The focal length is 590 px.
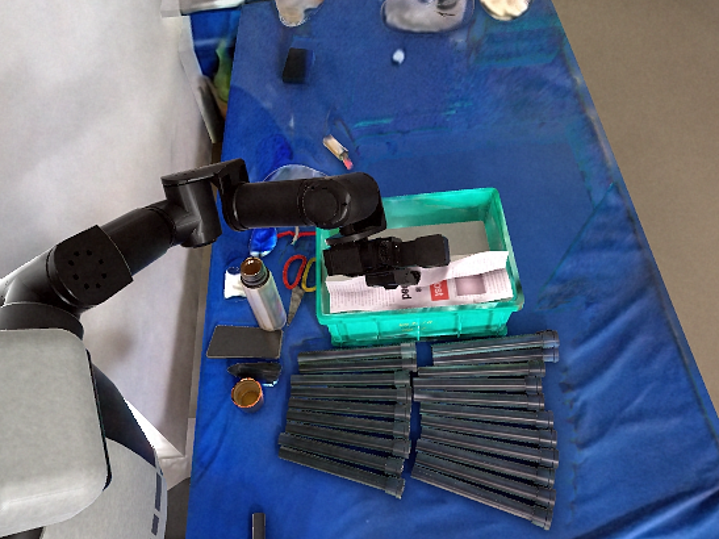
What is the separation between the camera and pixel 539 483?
1.082 m

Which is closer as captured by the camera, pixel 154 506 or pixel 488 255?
pixel 154 506

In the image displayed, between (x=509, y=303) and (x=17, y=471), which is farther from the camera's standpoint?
(x=509, y=303)

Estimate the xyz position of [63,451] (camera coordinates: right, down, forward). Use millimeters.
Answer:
(-226, 139, 434)

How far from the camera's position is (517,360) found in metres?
1.225

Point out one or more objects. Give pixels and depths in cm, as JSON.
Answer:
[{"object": "black phone", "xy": [235, 339], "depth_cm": 131.1}, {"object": "capped tube", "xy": [522, 451], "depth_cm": 110.9}]

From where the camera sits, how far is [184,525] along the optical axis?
149.8cm

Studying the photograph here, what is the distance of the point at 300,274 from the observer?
1.400m

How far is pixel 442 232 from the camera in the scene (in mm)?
1312

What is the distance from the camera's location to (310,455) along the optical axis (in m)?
1.136

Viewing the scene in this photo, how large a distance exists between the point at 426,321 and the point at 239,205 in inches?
18.82

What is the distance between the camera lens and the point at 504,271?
1189mm

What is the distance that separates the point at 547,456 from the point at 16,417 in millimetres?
928

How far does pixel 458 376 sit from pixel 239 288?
53.4cm

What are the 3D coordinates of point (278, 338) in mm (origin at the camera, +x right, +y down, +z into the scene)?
(-183, 154, 1304)

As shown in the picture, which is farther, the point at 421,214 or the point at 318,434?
the point at 421,214

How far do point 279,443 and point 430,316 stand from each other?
1.286 feet

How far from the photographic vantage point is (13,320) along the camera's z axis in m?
0.627
